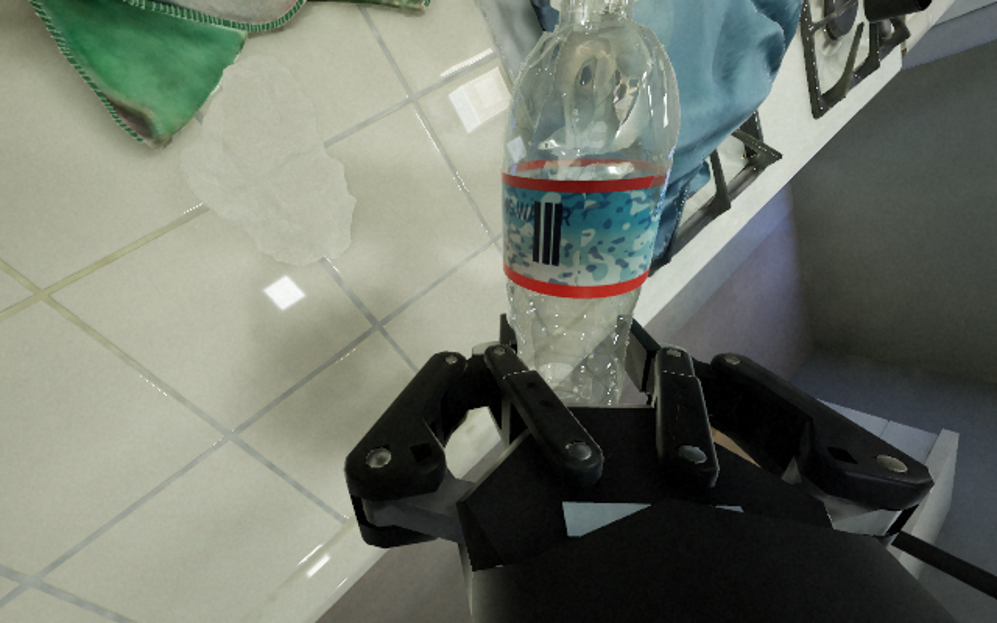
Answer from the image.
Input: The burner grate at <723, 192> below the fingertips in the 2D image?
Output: No.
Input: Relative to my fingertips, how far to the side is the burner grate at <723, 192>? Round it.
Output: Right by 0.21 m.
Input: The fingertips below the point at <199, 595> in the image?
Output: No.
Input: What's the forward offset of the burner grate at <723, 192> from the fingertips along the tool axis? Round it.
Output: 0.23 m.
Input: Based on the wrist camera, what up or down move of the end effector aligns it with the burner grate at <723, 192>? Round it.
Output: Up by 0.06 m.
